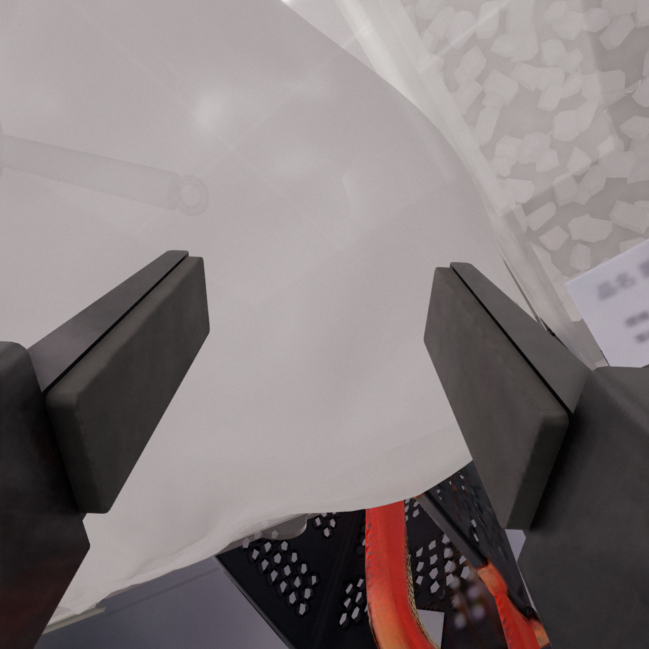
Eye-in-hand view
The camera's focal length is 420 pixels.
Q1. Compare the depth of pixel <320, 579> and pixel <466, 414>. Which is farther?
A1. pixel <320, 579>

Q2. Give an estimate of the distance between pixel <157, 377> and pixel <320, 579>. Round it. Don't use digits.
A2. ninety-four centimetres

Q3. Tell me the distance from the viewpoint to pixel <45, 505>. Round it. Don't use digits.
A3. four centimetres

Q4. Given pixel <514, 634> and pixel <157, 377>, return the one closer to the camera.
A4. pixel <157, 377>

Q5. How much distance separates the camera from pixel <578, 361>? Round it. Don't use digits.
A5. five centimetres

